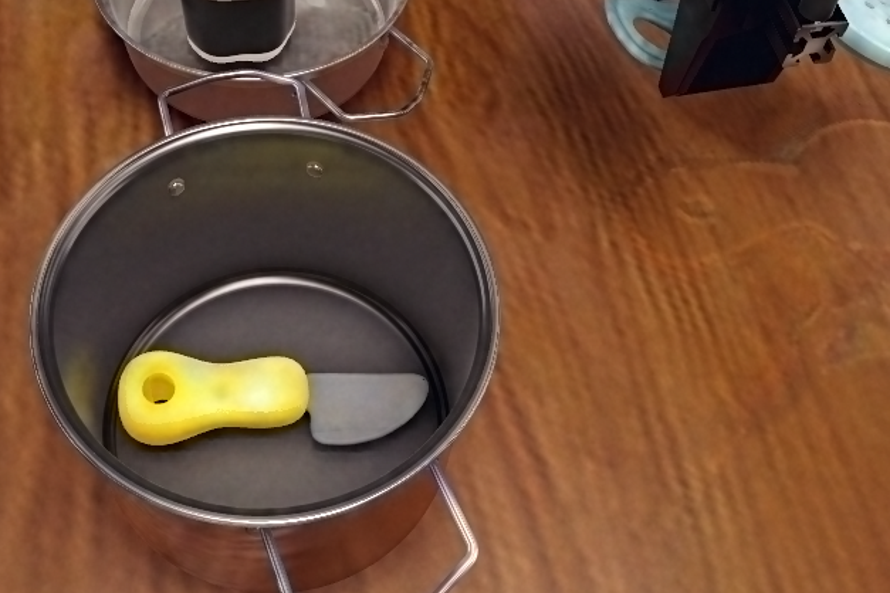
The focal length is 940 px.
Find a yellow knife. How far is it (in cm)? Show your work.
Position in the image: (266, 397)
Opposite edges: (117, 397), (425, 397)
Size in the image = 425 - 117 = 308 px
True size ~ 7.8 cm
Depth = focal length * true size / size in the image = 940 * 7.8 / 308 = 23.8 cm
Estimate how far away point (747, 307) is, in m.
0.27
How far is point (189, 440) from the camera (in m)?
0.24
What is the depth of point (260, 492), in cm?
23.8
